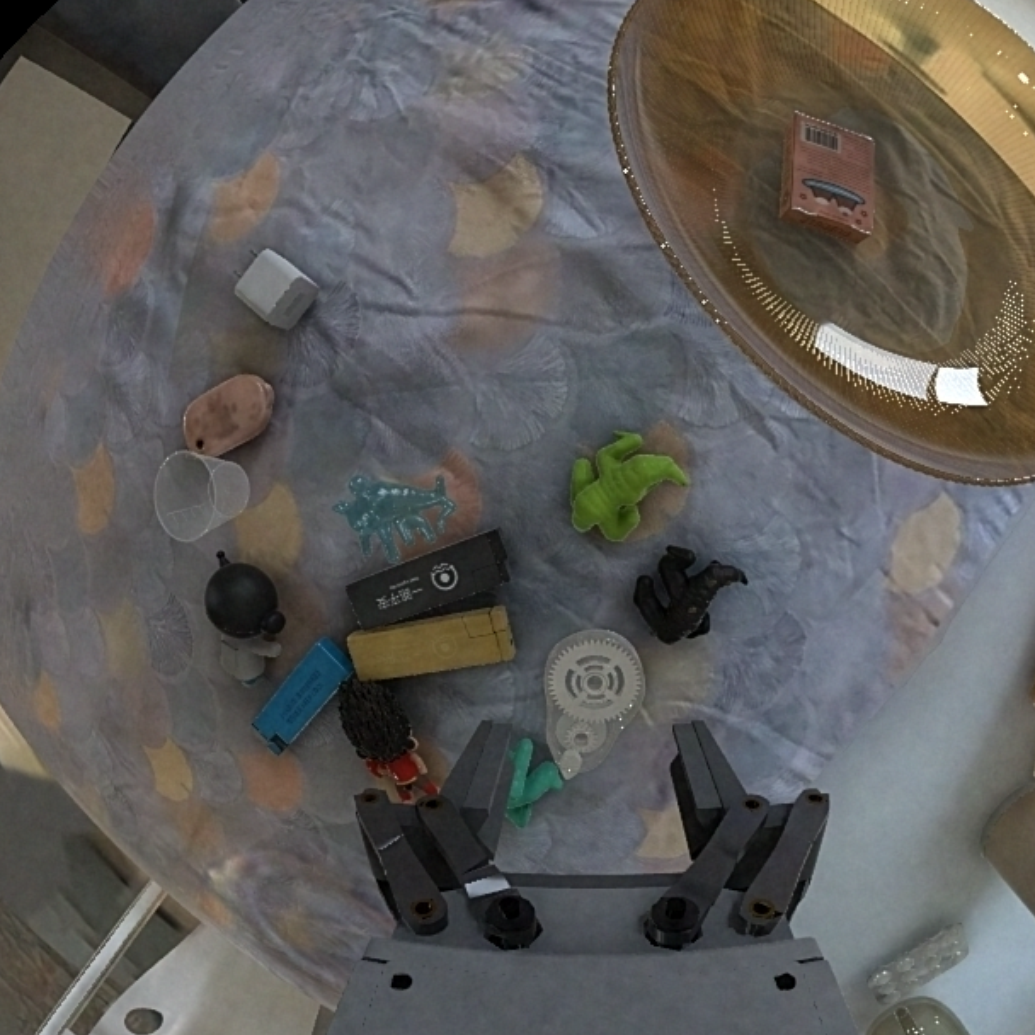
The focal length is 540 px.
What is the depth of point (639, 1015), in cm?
7.1
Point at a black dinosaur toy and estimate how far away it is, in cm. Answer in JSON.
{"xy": [673, 572], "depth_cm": 23.0}
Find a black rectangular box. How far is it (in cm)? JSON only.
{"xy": [414, 576], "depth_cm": 23.5}
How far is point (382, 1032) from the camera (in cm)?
6.4
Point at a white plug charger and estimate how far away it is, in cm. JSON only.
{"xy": [281, 288], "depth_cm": 19.0}
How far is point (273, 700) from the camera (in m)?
0.249
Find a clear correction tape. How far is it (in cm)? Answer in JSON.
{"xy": [581, 702], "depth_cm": 24.6}
